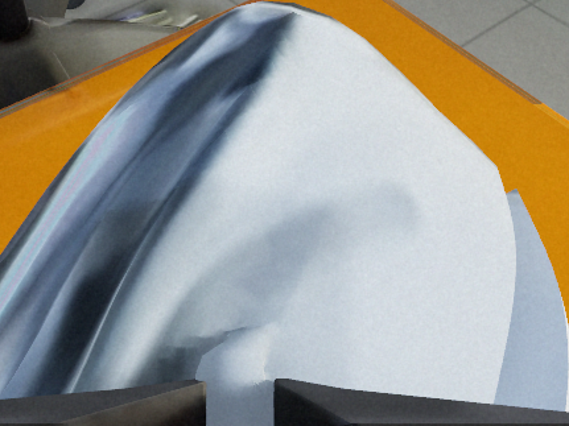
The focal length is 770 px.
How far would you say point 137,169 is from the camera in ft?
0.432

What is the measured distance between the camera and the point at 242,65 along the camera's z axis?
140 millimetres

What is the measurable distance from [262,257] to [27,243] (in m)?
0.053

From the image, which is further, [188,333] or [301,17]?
[301,17]

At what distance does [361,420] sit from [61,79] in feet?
2.945

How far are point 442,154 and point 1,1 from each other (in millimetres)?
810

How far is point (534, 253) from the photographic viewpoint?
0.180 m

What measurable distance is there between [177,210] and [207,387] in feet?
0.089

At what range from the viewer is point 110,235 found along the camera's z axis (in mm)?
124

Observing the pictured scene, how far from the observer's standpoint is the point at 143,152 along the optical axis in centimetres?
13.6

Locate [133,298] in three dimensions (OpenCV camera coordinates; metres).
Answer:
(-0.021, 0.012, 0.109)

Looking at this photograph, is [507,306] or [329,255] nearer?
[329,255]

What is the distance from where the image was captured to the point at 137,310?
0.109 m

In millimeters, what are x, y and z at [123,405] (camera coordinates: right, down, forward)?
(-12, 14, 58)

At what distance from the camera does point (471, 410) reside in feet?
0.172

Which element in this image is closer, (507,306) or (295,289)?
(295,289)

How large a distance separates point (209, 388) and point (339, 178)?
0.043 m

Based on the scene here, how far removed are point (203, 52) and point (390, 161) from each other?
0.151 feet

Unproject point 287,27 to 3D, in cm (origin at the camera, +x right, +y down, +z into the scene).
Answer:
(0.0, -3.4, 14.2)

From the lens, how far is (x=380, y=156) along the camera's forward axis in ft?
0.450

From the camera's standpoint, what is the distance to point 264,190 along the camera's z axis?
12.3cm
